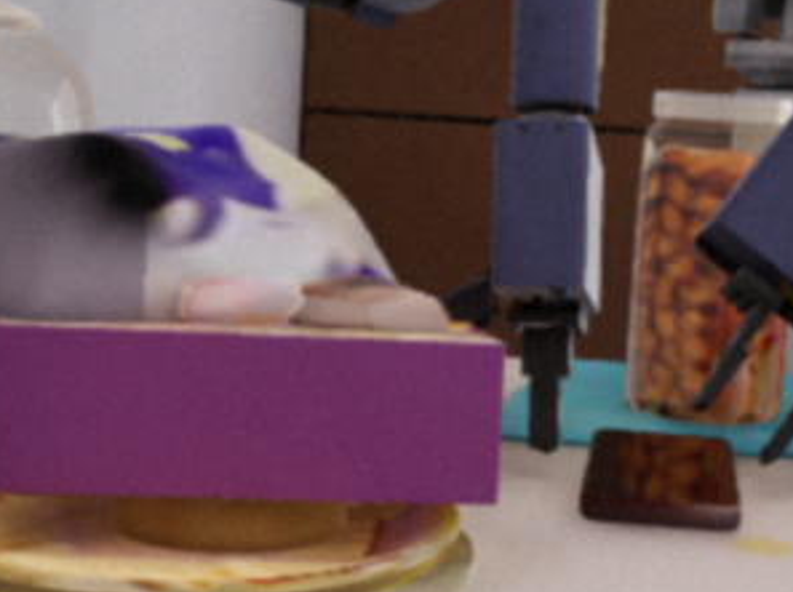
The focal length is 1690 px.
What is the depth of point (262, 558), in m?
0.680
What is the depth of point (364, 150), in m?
2.542
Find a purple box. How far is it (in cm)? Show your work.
Position in the image: (385, 428)
Edges: (212, 498), (217, 325)
Size in the image = √((217 - 212)² + (498 - 325)²) = 173 px
Physical size ≈ 6.8 cm
Distance from the camera = focal length · physical size / size in the image = 1690 · 6.8 / 173 = 66.4 cm
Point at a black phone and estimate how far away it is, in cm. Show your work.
Position in the image: (676, 500)
Edges: (585, 474), (738, 486)
Size in the image = √((738 - 585)² + (486 - 474)²) = 153 px
Physical size ≈ 7.7 cm
Distance from the camera = focal length · physical size / size in the image = 1690 · 7.7 / 153 = 85.1 cm
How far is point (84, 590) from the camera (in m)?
0.611
